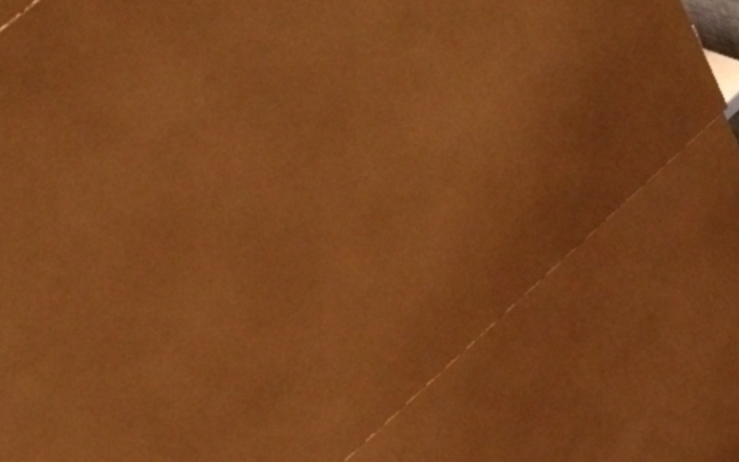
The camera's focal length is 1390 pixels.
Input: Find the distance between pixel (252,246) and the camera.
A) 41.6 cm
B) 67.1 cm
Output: B
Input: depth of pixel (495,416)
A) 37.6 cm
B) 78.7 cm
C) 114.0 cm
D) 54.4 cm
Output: B
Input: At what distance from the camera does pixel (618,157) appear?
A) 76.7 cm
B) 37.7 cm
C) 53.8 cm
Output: A
